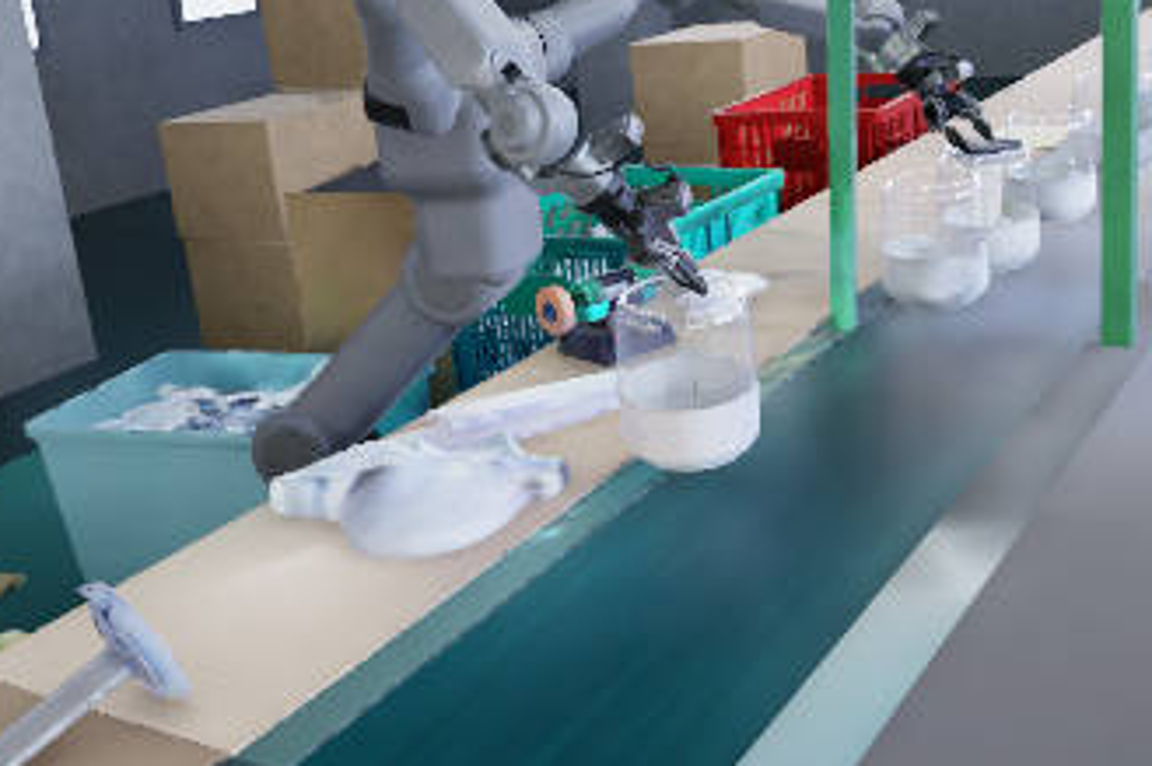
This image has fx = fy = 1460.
Question: Check whether the clear jar at (705, 386) measures more than 0.1 metres from side to side.
Answer: Yes

Question: Find which of the clear jar at (705, 386) and the white slab at (495, 403) lies farther from the camera.
Answer: The white slab

